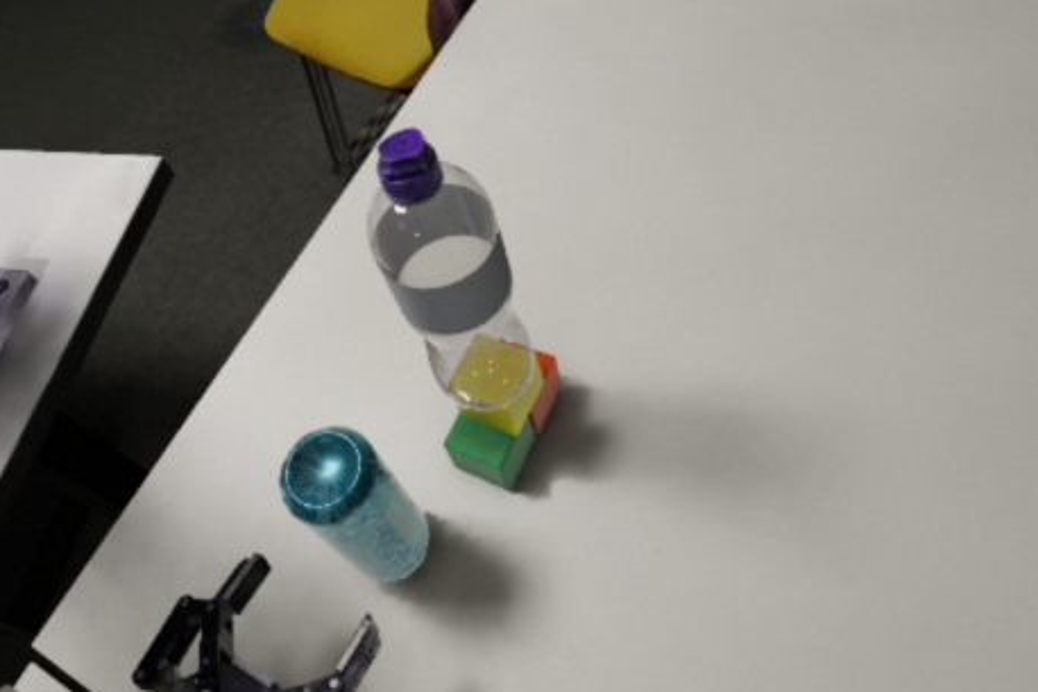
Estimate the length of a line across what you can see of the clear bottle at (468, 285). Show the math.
True size ~ 6.8 cm
Edge pixels: (402, 312), (509, 269)
Apparent size = sqrt((509 - 402)**2 + (312 - 269)**2) = 115 px
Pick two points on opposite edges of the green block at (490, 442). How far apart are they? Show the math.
True size ~ 6.3 cm
Edge pixels: (453, 425), (524, 458)
Apparent size = sqrt((524 - 453)**2 + (458 - 425)**2) = 78 px
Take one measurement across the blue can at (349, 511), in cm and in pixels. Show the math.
True size ~ 6.2 cm
Edge pixels: (321, 539), (392, 469)
Apparent size = sqrt((392 - 321)**2 + (539 - 469)**2) = 100 px
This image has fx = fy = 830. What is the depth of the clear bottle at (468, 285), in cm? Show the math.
Depth = focal length * true size / apparent size = 830 * 6.8 / 115 = 49.1 cm
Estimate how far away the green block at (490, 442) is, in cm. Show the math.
Depth = focal length * true size / apparent size = 830 * 6.3 / 78 = 67.0 cm
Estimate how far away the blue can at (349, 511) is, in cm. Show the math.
Depth = focal length * true size / apparent size = 830 * 6.2 / 100 = 51.5 cm
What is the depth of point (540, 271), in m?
0.760
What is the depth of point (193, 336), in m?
1.752
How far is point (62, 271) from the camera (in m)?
0.886
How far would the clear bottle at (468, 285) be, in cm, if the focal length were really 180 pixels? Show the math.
Depth = focal length * true size / apparent size = 180 * 6.8 / 115 = 10.6 cm
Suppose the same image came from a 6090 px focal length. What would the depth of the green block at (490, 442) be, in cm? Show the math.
Depth = focal length * true size / apparent size = 6090 * 6.3 / 78 = 491.9 cm
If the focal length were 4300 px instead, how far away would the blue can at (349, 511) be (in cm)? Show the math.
Depth = focal length * true size / apparent size = 4300 * 6.2 / 100 = 266.6 cm
